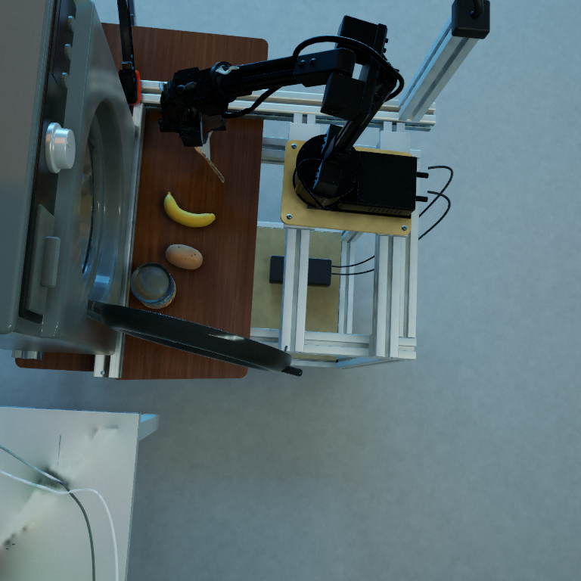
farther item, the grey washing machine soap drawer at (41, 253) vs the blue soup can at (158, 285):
The blue soup can
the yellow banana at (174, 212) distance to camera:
1.07 m
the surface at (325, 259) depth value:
1.70 m
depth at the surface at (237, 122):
1.14 m
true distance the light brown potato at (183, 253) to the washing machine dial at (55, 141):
0.42 m
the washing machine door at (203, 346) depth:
0.74 m
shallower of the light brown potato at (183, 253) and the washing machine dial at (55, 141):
The washing machine dial
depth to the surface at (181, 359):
1.07 m
